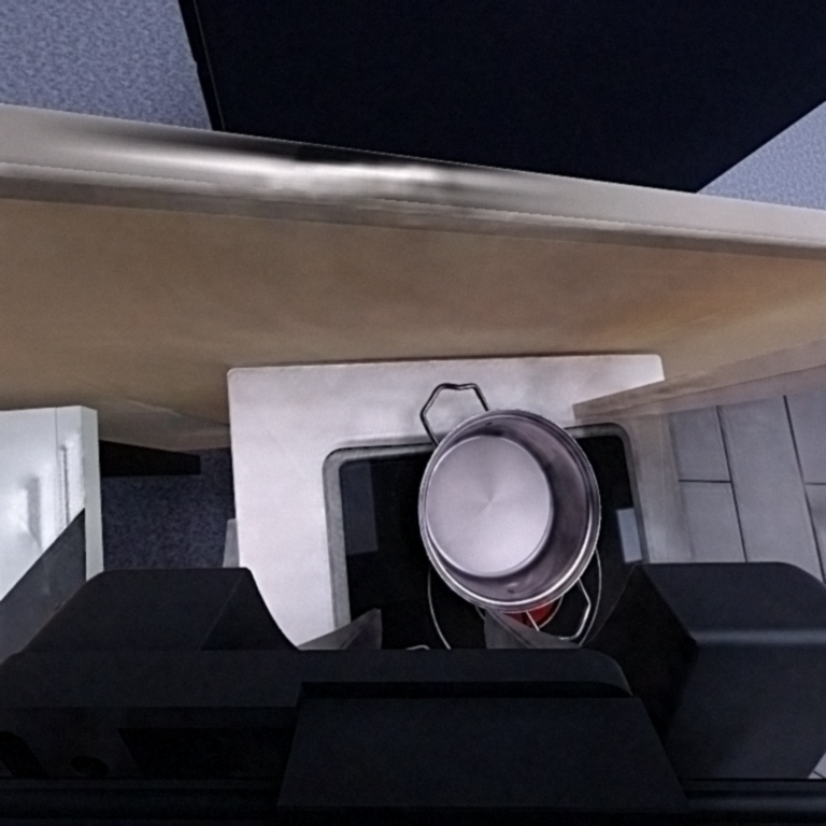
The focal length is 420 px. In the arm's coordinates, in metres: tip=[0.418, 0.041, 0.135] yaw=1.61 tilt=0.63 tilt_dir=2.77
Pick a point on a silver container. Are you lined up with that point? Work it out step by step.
Silver container: pixel (485, 540)
Going straight down, the gripper lands at: (394, 574)
Gap right in the image ≈ 0.051 m
Gap up in the image ≈ 0.014 m
Image right, in the arm's axes = (cos(yaw), sin(yaw)) = (cos(1.61), sin(1.61)) = (-0.039, 0.999)
Image up, in the arm's axes = (-sin(yaw), cos(yaw)) = (-0.999, -0.039)
Move = gap right · image right + gap up · image up = 0.051 · (-0.039, 0.999) + 0.014 · (-0.999, -0.039) = (-0.016, 0.050) m
Target = tip + move = (0.418, 0.041) + (-0.016, 0.050) = (0.402, 0.091) m
Length of the move = √((-0.016)² + 0.050²) = 0.052 m
Lined up (within 0.02 m)? 0.052 ≥ 0.02, so no
